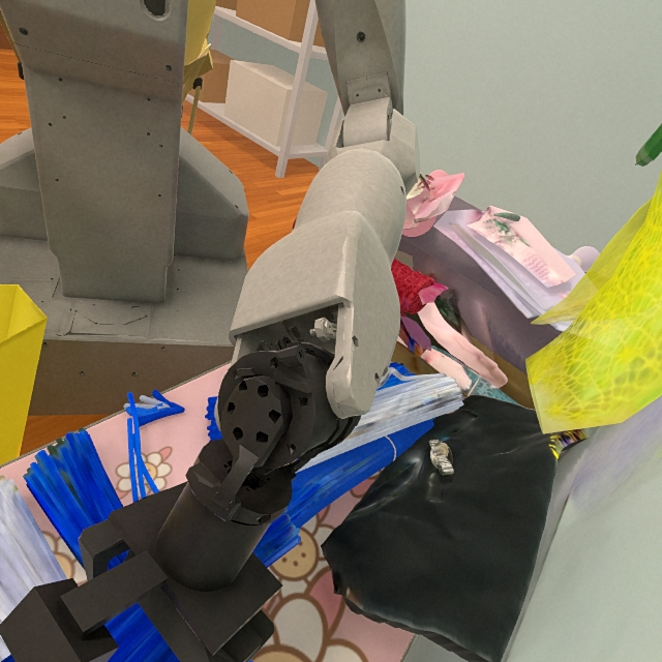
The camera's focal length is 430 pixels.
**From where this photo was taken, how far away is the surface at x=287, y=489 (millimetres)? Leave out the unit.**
268

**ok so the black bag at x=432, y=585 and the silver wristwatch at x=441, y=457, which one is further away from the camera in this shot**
silver wristwatch

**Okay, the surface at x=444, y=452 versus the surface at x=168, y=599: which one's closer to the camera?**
surface at x=168, y=599

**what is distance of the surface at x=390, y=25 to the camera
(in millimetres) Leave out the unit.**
517

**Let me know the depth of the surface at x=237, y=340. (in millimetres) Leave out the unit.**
284

